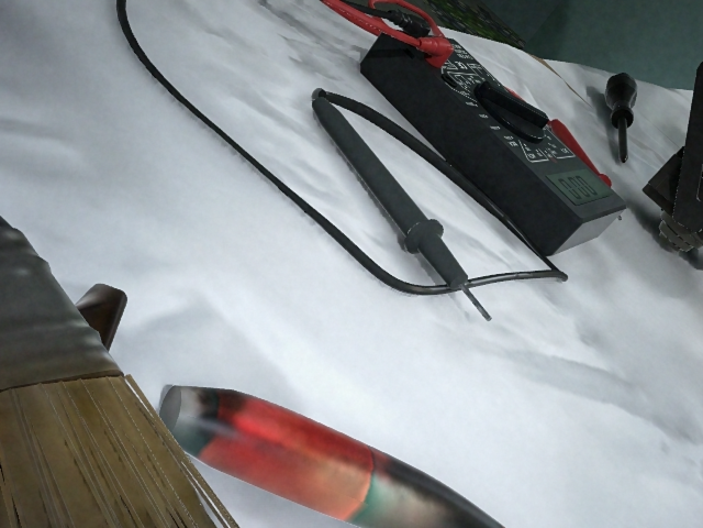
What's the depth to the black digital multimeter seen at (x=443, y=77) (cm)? Approx. 35.6 cm
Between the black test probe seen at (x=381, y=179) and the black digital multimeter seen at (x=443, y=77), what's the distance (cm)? Approx. 9.3 cm
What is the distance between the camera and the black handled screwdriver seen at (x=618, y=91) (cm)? Approx. 62.9 cm
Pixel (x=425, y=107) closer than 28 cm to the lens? No
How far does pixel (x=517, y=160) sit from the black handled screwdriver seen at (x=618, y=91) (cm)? Approx. 33.2 cm
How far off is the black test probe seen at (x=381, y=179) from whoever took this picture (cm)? Approx. 28.4 cm
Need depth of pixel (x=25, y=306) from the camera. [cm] Approx. 12.3 cm
